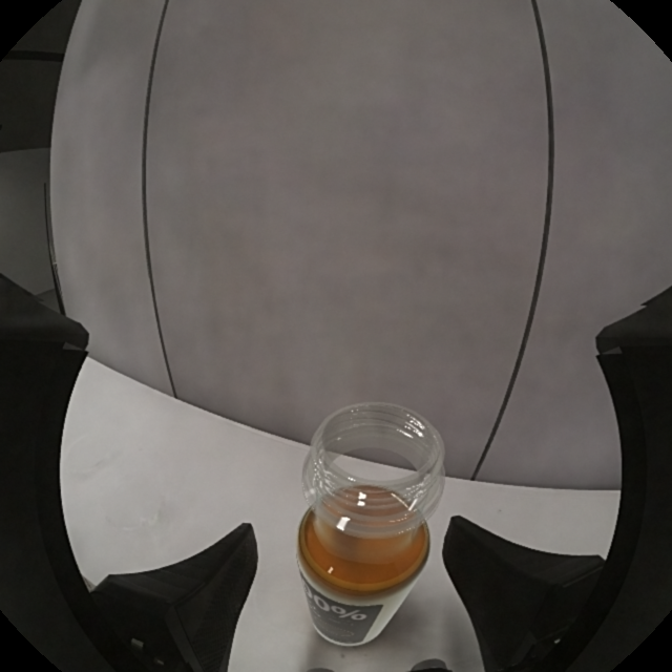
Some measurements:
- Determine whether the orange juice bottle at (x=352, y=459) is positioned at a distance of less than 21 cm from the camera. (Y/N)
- Y
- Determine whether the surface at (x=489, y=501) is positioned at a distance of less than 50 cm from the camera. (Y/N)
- Y
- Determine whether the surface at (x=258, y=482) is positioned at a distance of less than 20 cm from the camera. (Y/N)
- N
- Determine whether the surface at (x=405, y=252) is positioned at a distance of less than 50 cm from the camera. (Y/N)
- Y
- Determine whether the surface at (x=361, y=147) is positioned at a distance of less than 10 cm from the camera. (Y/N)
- N
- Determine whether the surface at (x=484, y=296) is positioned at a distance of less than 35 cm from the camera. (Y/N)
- Y
